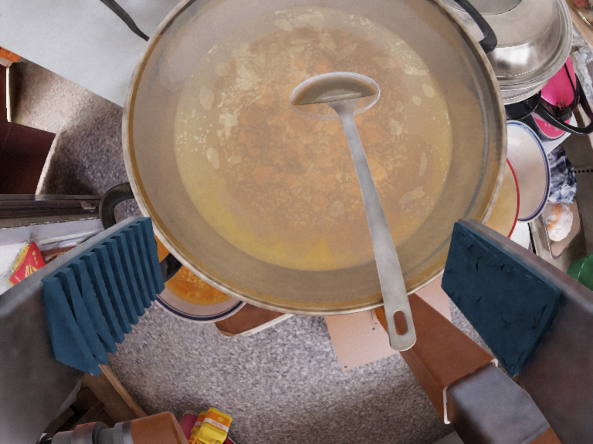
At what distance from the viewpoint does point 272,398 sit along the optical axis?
1.355 metres

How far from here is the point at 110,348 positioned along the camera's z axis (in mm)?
46

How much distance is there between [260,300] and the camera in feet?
0.650

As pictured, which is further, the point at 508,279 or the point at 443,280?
the point at 443,280

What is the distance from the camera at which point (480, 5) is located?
0.709 ft

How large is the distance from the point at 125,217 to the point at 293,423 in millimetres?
1622

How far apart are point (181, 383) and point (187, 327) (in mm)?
445

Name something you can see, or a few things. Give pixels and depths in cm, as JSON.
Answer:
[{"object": "grey metal ladle", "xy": [335, 96], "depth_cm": 23.0}, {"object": "covered steel steamer pot", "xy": [517, 95], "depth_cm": 30.5}]

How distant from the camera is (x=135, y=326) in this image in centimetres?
133.7

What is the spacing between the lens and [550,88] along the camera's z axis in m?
0.315

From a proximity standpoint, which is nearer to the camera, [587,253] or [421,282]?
[421,282]

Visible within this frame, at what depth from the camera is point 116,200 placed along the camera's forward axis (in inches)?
7.81

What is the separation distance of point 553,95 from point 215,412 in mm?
2068

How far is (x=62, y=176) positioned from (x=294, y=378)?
1959mm

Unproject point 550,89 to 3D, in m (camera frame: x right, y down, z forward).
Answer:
(0.518, -0.271, 0.315)

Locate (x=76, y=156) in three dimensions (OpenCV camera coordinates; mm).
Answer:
(-1414, -425, 1271)

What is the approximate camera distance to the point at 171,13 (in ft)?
0.599
